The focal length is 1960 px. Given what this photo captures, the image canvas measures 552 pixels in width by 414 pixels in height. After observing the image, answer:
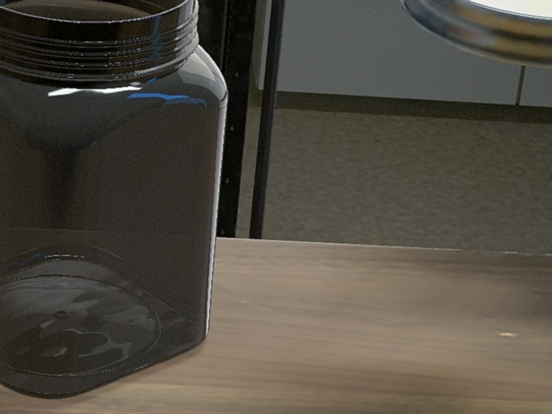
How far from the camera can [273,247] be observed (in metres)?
0.755

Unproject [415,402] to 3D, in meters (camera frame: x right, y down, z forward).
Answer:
(0.047, 0.066, 0.665)

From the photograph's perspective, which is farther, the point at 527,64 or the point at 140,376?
the point at 140,376

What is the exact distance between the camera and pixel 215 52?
1345 millimetres

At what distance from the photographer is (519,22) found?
0.559m

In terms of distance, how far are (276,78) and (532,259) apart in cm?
65.6

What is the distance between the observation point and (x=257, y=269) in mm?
738

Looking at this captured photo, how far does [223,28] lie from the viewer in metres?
1.331

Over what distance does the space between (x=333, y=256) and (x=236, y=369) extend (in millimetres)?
94

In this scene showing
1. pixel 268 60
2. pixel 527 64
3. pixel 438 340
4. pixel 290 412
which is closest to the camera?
pixel 527 64

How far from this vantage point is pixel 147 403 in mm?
649

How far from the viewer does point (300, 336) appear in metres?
0.697

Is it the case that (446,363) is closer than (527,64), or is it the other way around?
(527,64)

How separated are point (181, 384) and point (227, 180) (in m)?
0.695

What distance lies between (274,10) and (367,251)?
64.1cm

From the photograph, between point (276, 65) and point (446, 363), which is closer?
point (446, 363)

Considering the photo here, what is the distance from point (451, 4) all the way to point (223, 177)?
0.786 meters

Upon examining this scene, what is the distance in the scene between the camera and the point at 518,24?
560 millimetres

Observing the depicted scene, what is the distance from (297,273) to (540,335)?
0.094 m

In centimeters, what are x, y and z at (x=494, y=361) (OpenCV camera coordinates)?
(7.7, 5.5, 69.4)

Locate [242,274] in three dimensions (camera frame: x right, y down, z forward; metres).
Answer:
(-0.012, 0.025, 0.733)

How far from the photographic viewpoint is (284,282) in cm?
73.1

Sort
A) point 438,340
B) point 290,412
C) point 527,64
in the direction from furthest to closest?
point 438,340 > point 290,412 > point 527,64
